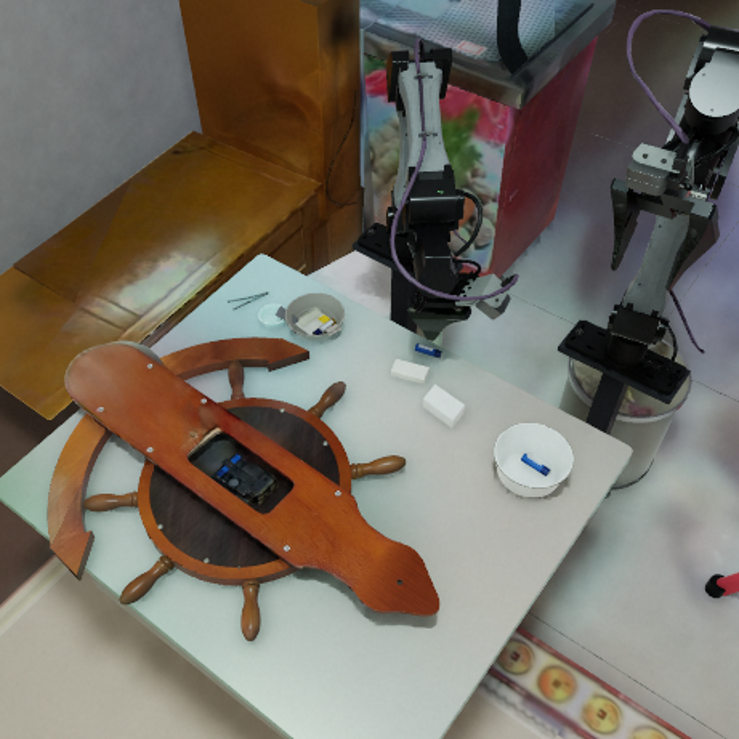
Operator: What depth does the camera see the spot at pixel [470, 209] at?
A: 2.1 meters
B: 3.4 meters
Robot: A
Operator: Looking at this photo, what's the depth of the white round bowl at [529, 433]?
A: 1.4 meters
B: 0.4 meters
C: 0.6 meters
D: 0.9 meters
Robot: A
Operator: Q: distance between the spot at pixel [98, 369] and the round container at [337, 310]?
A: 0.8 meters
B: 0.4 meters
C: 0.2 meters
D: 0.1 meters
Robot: B
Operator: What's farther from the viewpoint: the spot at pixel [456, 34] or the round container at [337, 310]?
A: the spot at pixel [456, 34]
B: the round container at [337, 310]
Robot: A
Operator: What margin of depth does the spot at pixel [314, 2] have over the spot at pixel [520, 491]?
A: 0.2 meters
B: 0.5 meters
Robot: B
